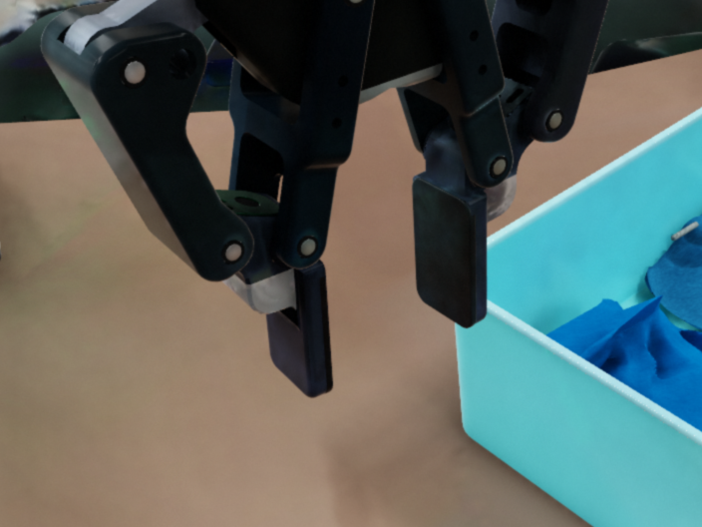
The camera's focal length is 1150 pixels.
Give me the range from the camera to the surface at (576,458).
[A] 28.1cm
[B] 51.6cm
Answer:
[B] 51.6cm
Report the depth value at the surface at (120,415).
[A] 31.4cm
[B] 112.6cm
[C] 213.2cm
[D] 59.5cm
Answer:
[D] 59.5cm
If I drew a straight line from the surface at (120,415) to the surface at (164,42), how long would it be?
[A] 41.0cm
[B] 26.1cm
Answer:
[A] 41.0cm
